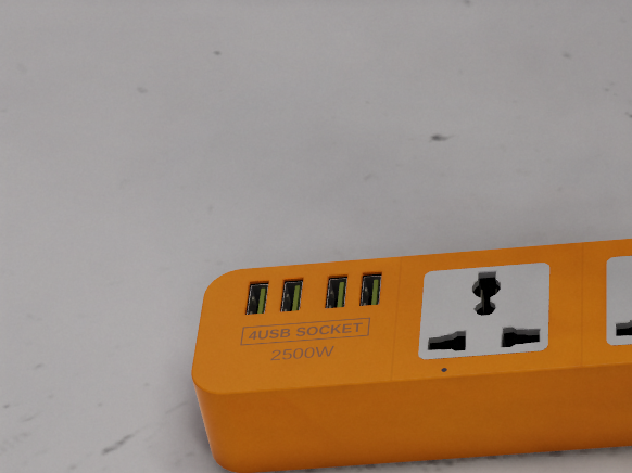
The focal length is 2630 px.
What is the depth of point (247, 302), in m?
0.719
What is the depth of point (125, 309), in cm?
77.0
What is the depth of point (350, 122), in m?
0.822
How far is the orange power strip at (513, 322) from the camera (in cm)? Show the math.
Real size ≈ 5.8 cm
Edge pixels: (508, 248), (523, 453)
Apparent size = √((523 − 508)² + (453 − 248)²) = 206 px
Depth = focal length × real size ÷ apparent size = 2630 × 5.8 ÷ 206 = 74.0 cm
